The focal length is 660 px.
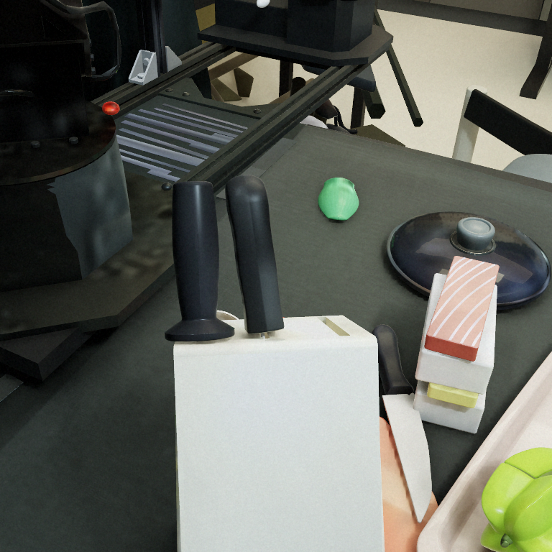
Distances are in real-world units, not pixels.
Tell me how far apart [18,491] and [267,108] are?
490mm

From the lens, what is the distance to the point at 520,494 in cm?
28.8

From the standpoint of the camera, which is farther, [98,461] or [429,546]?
[98,461]

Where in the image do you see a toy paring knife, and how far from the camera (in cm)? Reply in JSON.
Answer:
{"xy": [419, 453], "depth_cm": 34.3}

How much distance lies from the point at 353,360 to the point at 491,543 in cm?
13.2

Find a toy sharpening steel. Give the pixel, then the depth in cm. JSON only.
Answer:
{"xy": [201, 240], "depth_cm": 22.1}

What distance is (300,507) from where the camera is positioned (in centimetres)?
22.2

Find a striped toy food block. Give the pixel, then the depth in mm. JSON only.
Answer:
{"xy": [455, 315], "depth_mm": 343}

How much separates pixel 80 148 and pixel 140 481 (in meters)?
0.194

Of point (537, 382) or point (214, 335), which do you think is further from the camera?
point (537, 382)

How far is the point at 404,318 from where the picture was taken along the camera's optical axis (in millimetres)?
440

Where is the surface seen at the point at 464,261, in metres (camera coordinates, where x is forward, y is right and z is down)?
(0.381, 0.110, -0.008)

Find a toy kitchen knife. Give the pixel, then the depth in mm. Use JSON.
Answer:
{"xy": [257, 228], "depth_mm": 224}

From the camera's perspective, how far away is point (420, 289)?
454 mm

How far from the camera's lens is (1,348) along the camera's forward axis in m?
0.365

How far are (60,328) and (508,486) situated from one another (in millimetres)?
251

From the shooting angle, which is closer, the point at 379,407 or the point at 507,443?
the point at 507,443

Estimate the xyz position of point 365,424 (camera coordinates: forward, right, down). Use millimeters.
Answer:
(222, 30, 50)

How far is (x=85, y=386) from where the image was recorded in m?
0.384

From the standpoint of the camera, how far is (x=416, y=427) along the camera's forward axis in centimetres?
35.6

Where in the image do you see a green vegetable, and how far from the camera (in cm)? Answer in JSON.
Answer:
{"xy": [343, 199], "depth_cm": 54.3}

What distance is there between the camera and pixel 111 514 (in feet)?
1.045

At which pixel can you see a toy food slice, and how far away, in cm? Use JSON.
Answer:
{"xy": [464, 395], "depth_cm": 34.4}
